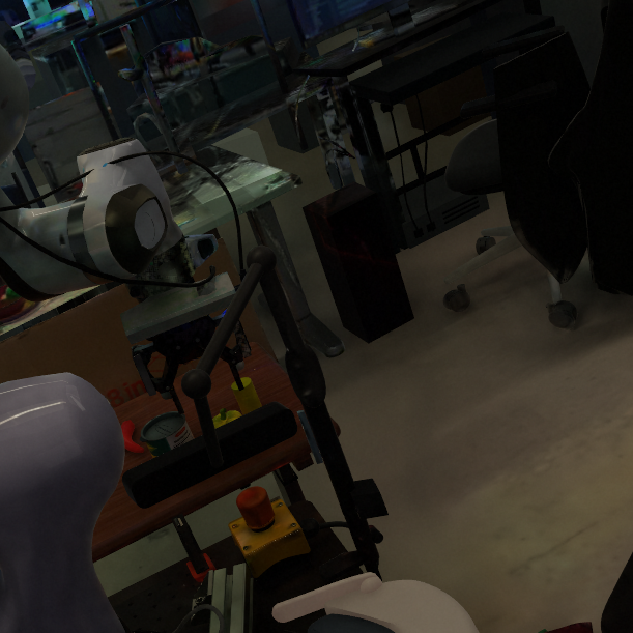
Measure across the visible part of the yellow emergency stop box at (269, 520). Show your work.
Actual span ~ 11.6 cm
Opposite edges: (250, 486), (299, 573)
Apparent span = sqrt((299 - 250)**2 + (573 - 486)**2) = 100 px
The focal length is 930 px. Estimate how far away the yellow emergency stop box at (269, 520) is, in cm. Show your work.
Depth = focal length * actual span / apparent span = 930 * 11.6 / 100 = 107.9 cm
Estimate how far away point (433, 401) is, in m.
2.590
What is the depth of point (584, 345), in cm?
256.3
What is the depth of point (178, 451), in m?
0.886
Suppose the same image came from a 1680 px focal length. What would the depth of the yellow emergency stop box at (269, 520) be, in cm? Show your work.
Depth = focal length * actual span / apparent span = 1680 * 11.6 / 100 = 194.9 cm
